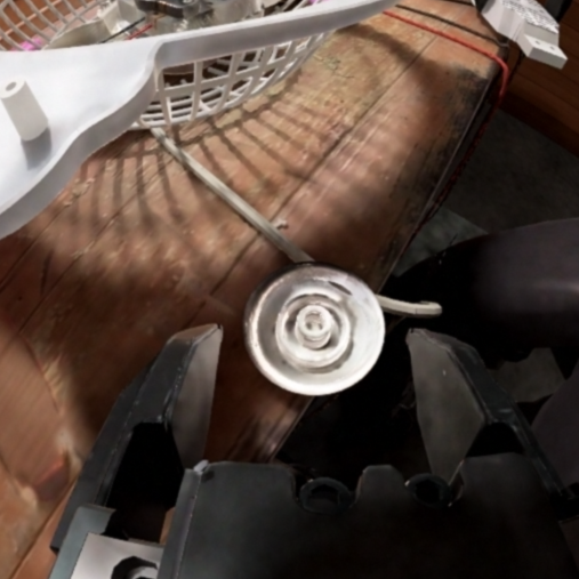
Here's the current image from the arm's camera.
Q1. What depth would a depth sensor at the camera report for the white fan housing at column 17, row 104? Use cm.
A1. 6.1

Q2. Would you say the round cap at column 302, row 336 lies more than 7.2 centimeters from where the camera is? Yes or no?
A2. Yes

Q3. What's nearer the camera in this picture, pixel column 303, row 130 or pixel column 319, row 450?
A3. pixel column 303, row 130

